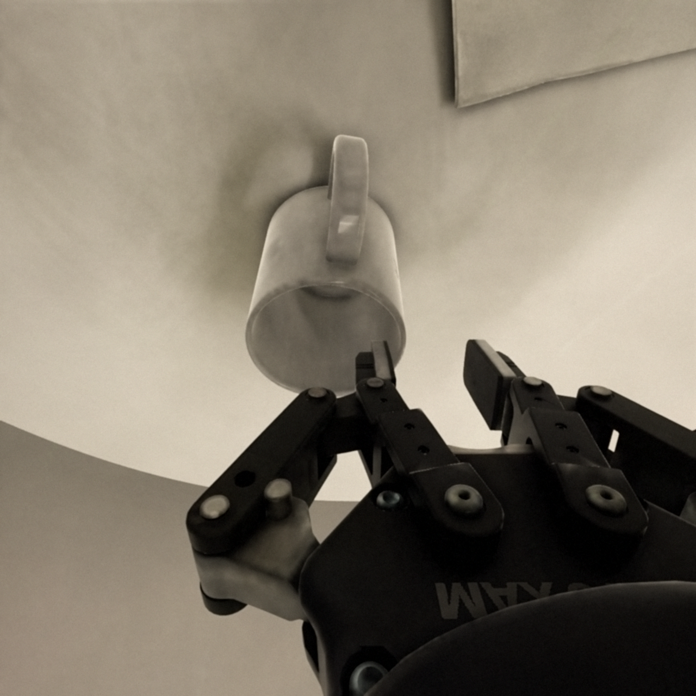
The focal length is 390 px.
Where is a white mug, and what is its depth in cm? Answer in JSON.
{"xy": [293, 324], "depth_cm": 25.0}
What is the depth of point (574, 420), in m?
0.10
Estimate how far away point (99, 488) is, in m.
0.67
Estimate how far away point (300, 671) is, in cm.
61.3
